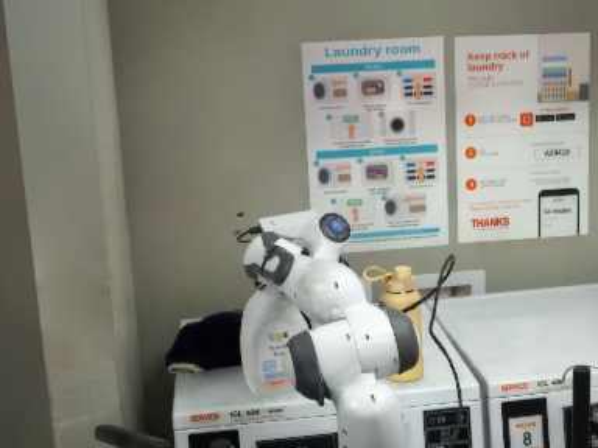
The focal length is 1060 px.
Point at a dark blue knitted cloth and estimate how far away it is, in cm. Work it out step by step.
Location: (200, 339)
Endpoints: (204, 317), (204, 372)
Span in the image = 372 - 317 = 55 px
True span ≈ 13.2 cm
Depth = focal length · true span / span in the image = 1060 · 13.2 / 55 = 254.4 cm
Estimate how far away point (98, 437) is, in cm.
185.3
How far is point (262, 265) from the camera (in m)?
1.931
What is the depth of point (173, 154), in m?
2.926
